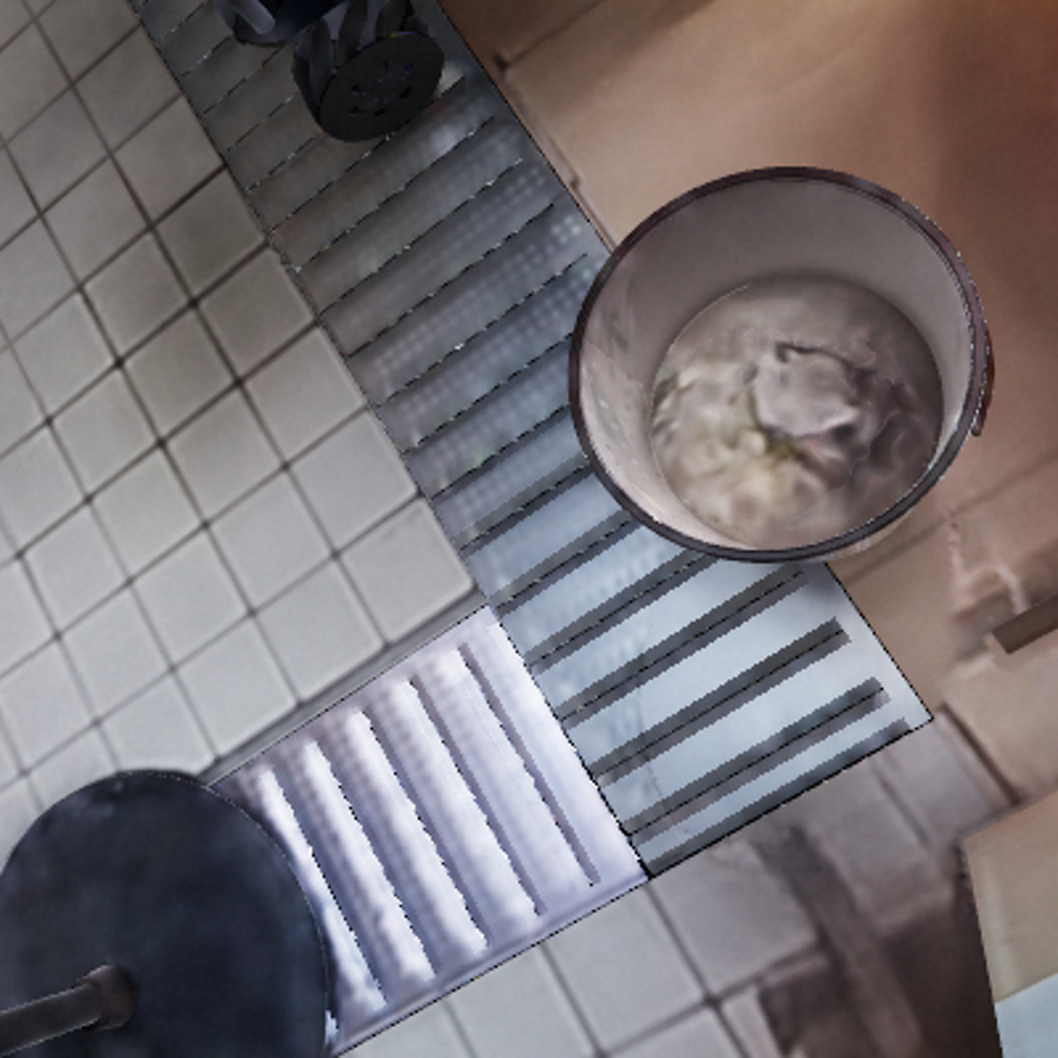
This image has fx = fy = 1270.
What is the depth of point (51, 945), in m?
1.288
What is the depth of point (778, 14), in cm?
116.7
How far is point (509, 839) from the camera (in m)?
1.169
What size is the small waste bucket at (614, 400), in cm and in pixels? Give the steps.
Real size ~ 26.5 cm
Edge pixels: (629, 514), (926, 217)
Size in pixels = sqrt((926 - 629)**2 + (514 - 217)**2) = 420 px
